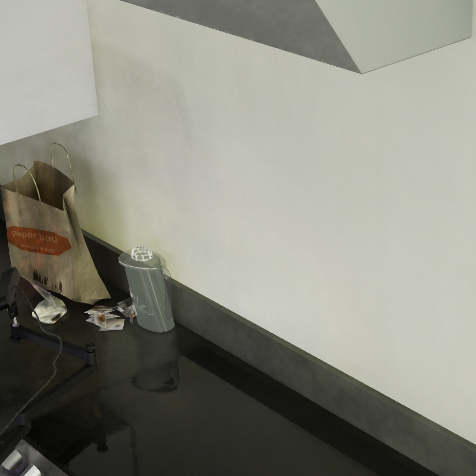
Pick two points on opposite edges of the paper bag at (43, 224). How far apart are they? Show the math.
Actual span ≈ 34.4 cm
Endpoints: (26, 168), (65, 296)
Apparent span = √((65 - 26)² + (296 - 168)²) = 134 px
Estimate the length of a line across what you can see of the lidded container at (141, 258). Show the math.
Actual span ≈ 11.3 cm
Endpoints: (118, 258), (164, 258)
Apparent span = 164 - 118 = 46 px
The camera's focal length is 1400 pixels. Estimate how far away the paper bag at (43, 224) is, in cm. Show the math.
Depth = focal length × actual span / apparent span = 1400 × 34.4 / 134 = 359.4 cm
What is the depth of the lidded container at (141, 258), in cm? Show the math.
Depth = focal length × actual span / apparent span = 1400 × 11.3 / 46 = 343.9 cm
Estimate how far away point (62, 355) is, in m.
3.306
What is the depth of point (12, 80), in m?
3.272
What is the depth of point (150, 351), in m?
3.289
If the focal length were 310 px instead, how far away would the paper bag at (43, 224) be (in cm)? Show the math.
Depth = focal length × actual span / apparent span = 310 × 34.4 / 134 = 79.6 cm
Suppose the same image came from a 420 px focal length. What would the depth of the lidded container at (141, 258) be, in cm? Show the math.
Depth = focal length × actual span / apparent span = 420 × 11.3 / 46 = 103.2 cm
